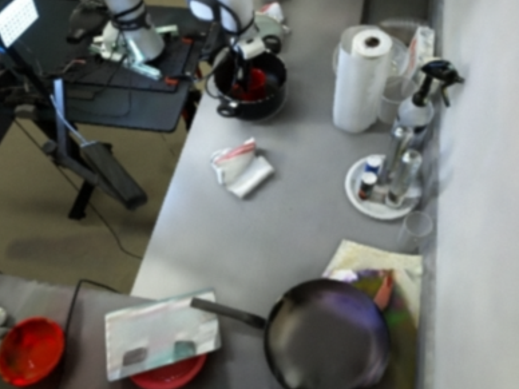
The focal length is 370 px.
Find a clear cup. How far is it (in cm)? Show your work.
Location: (413, 230)
Opposite edges: (399, 247), (426, 214)
Span in pixels = √((426 − 399)² + (247 − 214)²) = 43 px
Real span ≈ 12.0 cm
Distance = focal length × real span / span in pixels = 370 × 12.0 / 43 = 103.3 cm
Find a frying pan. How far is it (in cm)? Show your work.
Location: (328, 346)
Opposite edges: (266, 362), (338, 280)
Span in pixels = √((338 − 266)² + (362 − 280)²) = 109 px
Real span ≈ 27.8 cm
Distance = focal length × real span / span in pixels = 370 × 27.8 / 109 = 94.4 cm
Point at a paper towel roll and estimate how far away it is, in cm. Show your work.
Location: (372, 44)
Opposite edges: (337, 76), (386, 81)
Span in pixels = √((386 − 337)² + (81 − 76)²) = 49 px
Real span ≈ 14.7 cm
Distance = focal length × real span / span in pixels = 370 × 14.7 / 49 = 111.0 cm
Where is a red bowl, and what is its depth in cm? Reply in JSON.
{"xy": [44, 345], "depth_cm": 99.5}
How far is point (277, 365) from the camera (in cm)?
93.4
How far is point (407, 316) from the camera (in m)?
0.966
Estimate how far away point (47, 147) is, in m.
0.854
